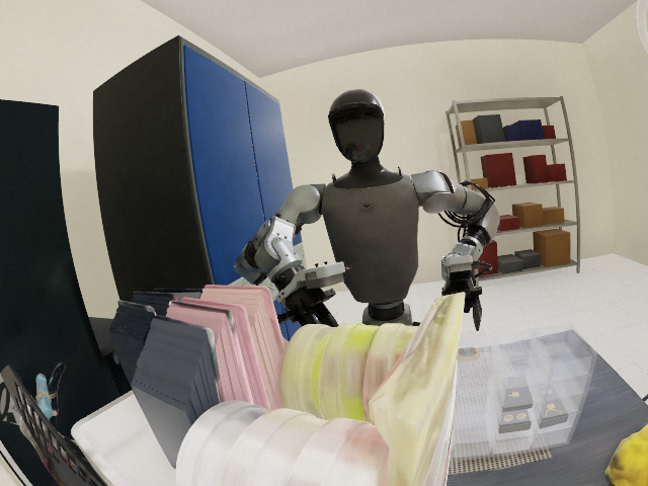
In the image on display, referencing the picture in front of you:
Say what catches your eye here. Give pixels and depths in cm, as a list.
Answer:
- pale green packet (427,376): 9.9 cm

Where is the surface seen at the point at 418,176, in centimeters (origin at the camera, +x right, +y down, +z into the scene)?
(19.8, -13.9, 59.8)

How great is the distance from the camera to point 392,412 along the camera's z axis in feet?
0.277

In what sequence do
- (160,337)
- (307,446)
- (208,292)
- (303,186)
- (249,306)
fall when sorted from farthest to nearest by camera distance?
1. (303,186)
2. (208,292)
3. (249,306)
4. (160,337)
5. (307,446)

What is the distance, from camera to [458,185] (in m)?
0.607

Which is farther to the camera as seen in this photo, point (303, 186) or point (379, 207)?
point (303, 186)

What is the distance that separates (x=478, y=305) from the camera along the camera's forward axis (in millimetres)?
486

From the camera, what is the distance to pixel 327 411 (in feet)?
0.533

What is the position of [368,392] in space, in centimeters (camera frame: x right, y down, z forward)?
(2.4, 8.3, 15.1)

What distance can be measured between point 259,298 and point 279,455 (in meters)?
0.099

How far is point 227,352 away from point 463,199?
599 mm

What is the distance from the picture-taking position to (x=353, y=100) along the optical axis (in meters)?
0.510

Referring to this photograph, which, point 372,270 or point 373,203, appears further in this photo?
point 372,270

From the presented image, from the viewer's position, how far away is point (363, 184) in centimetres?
60.5

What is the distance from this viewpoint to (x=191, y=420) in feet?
0.383

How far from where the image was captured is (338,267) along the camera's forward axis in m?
0.414

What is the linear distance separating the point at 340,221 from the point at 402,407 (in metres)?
0.546

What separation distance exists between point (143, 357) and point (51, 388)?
33.9 cm
